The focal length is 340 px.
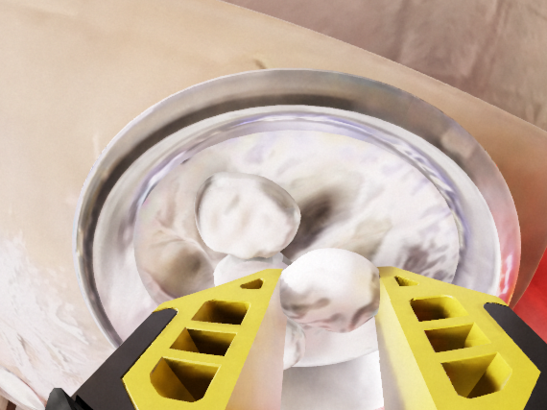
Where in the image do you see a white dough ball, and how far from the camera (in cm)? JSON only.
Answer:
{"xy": [353, 296], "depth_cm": 8.6}

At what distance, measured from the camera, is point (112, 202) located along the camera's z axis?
0.094 metres

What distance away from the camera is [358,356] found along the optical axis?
14.5 centimetres

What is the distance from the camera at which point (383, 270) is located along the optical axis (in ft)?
0.291

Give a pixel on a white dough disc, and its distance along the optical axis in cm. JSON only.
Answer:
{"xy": [35, 396], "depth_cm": 24.0}

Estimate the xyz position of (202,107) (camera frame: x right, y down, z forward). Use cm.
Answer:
(-1.7, -2.2, 7.6)

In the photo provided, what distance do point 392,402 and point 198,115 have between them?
0.083 metres

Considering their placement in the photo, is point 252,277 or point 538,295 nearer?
point 252,277

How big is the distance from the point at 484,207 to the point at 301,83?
0.063 metres

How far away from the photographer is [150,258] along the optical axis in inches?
4.72

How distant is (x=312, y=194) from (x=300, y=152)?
21 millimetres

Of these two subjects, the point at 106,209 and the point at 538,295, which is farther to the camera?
the point at 538,295

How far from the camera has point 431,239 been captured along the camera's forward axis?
0.346ft

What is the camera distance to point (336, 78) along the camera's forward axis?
0.233ft

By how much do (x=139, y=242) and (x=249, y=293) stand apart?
52 mm

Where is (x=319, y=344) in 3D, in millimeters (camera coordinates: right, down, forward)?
(18, 61, 140)

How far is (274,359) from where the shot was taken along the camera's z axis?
0.082 metres

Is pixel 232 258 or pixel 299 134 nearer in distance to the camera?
pixel 299 134

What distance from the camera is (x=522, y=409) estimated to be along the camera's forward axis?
0.034m
